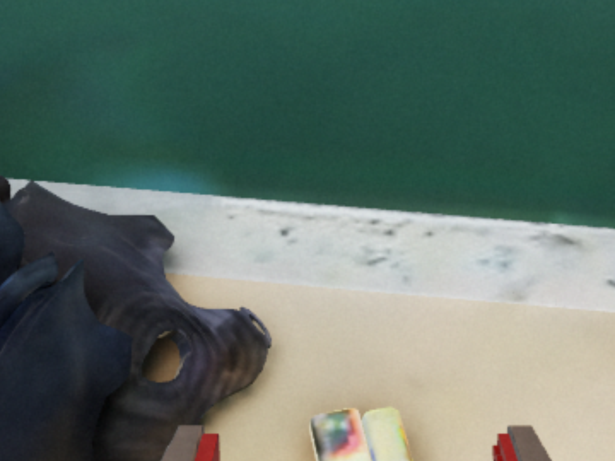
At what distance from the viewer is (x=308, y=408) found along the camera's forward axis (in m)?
0.306

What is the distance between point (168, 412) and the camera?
296 millimetres

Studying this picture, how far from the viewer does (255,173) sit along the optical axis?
0.371 meters

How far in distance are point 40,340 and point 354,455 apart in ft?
0.290

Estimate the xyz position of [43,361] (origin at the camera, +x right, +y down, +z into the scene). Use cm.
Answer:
(-6.7, 3.3, 26.9)

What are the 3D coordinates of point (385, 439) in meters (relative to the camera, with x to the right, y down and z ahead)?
(0.021, 0.057, 0.288)

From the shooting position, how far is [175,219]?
0.354 metres

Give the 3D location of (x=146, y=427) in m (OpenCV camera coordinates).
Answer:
(-0.044, 0.054, 0.293)

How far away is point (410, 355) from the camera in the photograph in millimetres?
318

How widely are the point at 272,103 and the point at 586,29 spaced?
13.7cm

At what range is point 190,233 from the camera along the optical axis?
0.350m

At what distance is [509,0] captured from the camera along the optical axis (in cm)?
43.5

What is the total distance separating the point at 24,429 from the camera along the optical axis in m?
0.254

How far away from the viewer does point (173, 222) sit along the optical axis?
0.353 m
